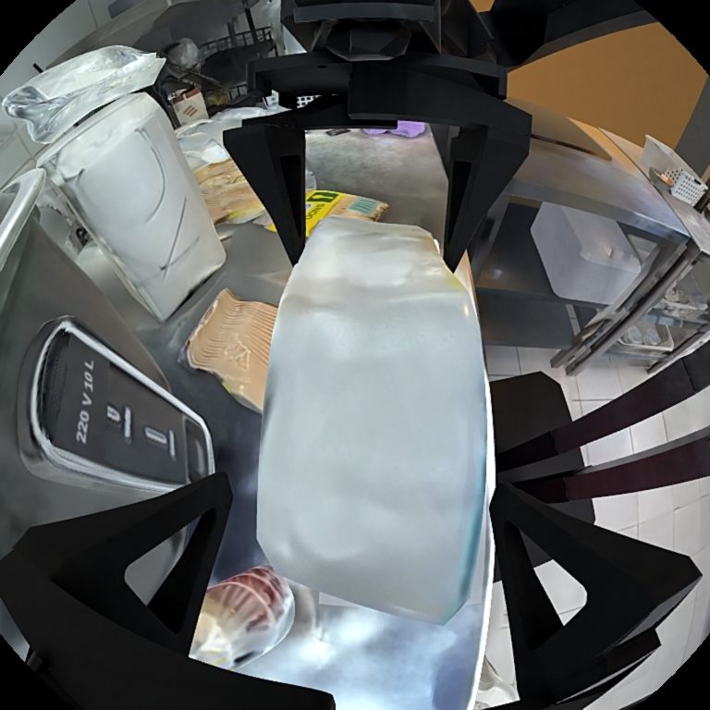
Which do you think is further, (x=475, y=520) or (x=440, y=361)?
(x=440, y=361)

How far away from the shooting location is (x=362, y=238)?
0.553ft

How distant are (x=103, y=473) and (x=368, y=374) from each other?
0.427ft

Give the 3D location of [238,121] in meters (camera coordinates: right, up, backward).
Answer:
(-0.244, 0.492, -0.494)

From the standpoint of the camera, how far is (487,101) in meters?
0.08

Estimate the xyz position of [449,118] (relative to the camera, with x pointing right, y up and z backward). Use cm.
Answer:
(3.4, 8.5, -8.6)

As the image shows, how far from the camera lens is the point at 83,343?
11.0cm

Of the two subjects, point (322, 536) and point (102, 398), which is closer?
point (322, 536)

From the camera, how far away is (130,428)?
13.5cm

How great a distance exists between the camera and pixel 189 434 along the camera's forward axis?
20.6cm

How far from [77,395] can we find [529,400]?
1.04 meters

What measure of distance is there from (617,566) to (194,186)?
398 mm

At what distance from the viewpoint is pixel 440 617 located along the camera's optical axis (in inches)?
2.85

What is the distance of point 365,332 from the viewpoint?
12.3cm

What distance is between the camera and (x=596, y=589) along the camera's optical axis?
0.125 ft

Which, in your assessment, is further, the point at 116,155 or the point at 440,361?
the point at 116,155

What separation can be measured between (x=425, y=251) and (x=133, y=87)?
0.29m
